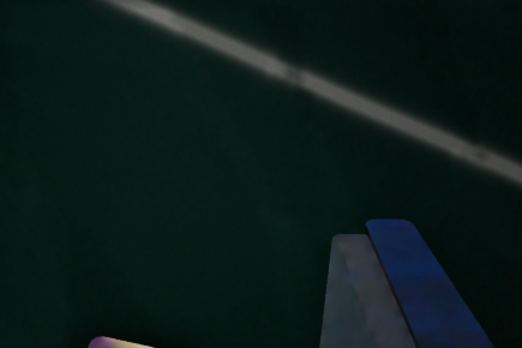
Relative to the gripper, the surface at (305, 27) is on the right.
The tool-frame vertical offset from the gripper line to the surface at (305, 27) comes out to 1.0 cm up.
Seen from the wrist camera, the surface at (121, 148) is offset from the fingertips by 0.3 cm to the right.
